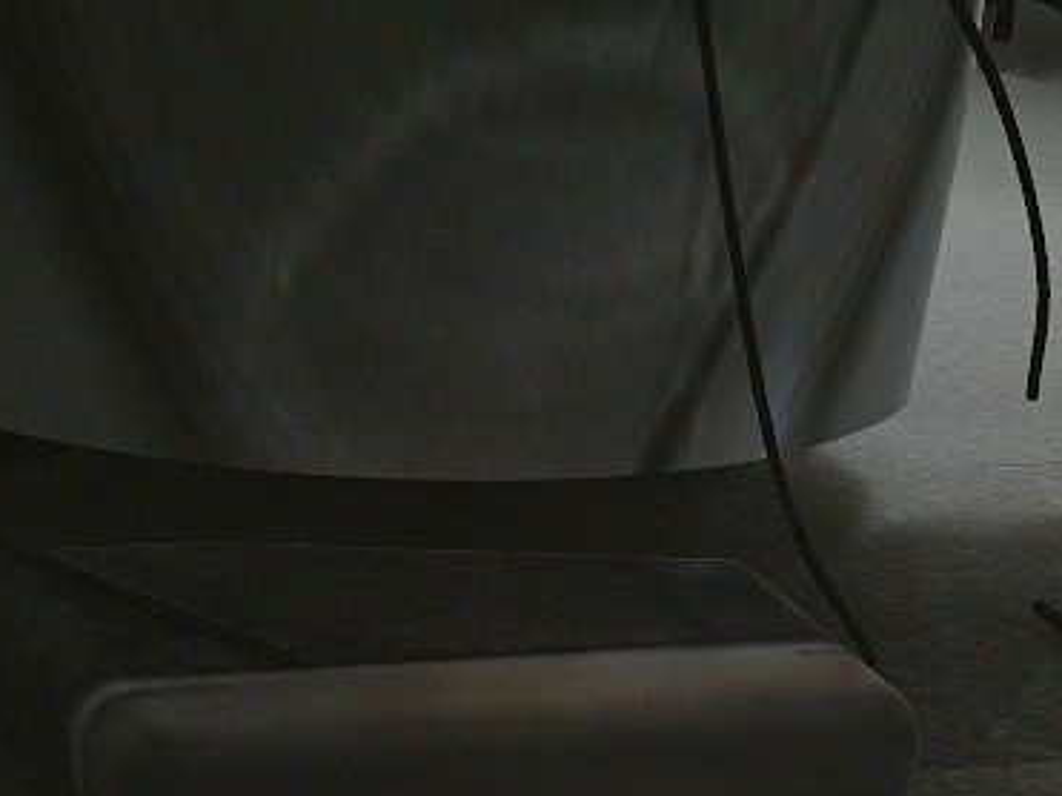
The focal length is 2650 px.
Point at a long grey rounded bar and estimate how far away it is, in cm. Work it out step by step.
Position in the image: (456, 700)
Endpoints: (5, 716), (884, 680)
Span in the image = sqrt((884 - 5)^2 + (716 - 680)^2) = 880 px
Real span: about 33.0 cm
Distance from the camera = focal length * real span / span in the image = 2650 * 33.0 / 880 = 99.4 cm
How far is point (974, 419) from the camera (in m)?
1.63
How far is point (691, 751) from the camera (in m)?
0.98
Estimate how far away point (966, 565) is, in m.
1.36
